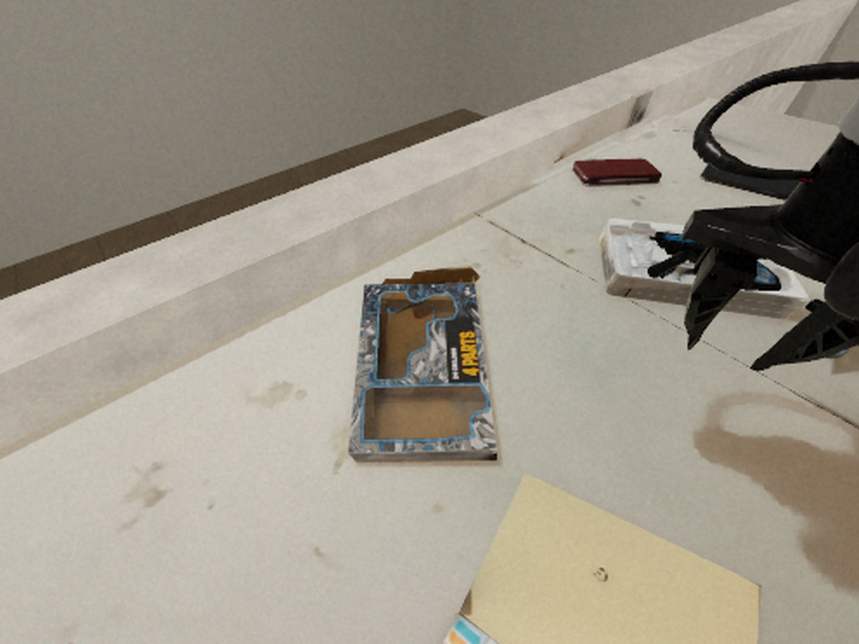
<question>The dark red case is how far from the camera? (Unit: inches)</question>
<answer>28.9</answer>
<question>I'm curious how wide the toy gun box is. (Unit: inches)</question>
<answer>6.0</answer>
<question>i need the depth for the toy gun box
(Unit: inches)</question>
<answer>17.5</answer>
